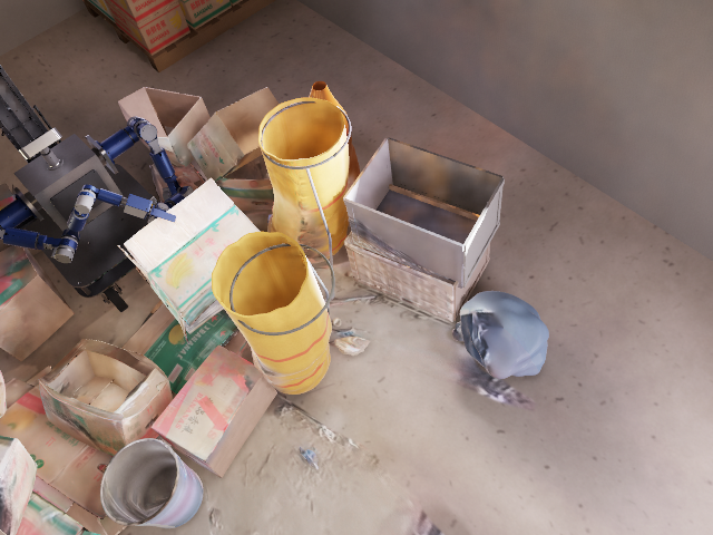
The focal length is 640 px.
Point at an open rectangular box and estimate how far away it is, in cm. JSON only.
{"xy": [392, 214], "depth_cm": 280.8}
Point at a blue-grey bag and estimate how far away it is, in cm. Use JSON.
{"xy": [490, 332], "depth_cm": 258.1}
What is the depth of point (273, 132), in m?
2.499
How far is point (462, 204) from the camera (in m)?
2.744
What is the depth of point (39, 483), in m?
2.471
